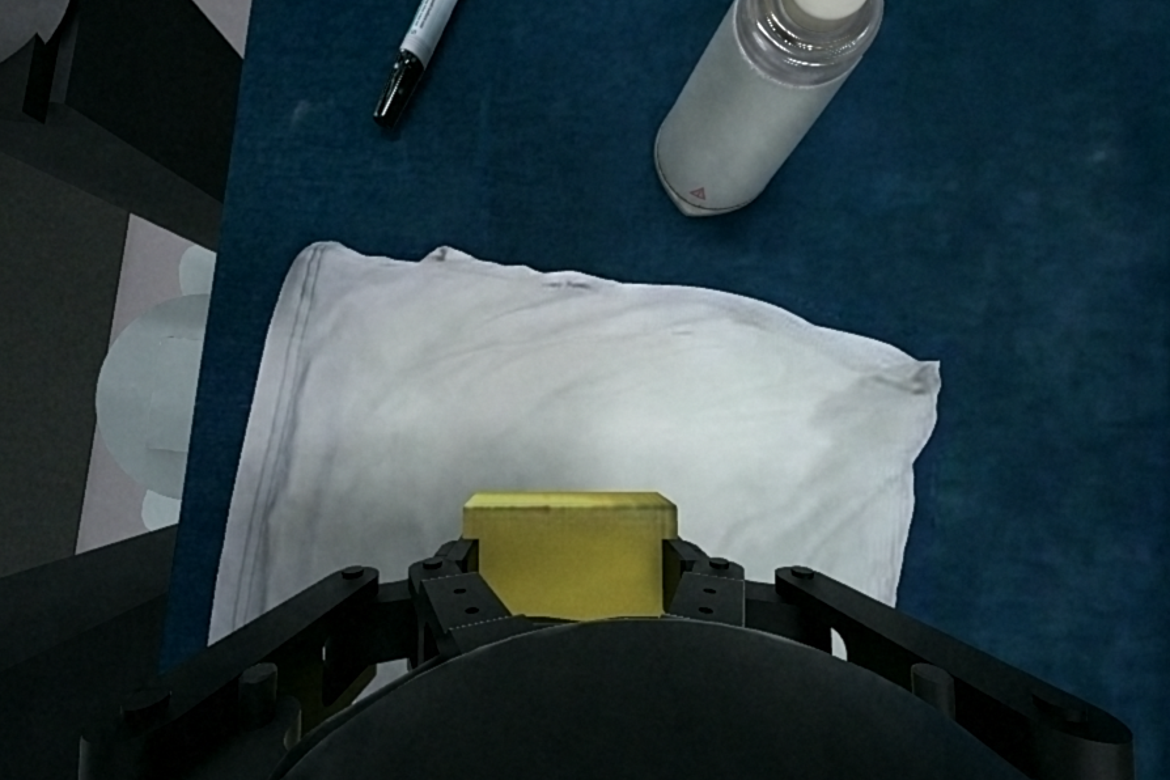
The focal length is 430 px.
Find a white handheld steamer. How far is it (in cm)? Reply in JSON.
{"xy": [754, 67], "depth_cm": 17.3}
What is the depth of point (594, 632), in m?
0.03
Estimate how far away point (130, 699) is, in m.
0.06
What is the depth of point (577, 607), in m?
0.14
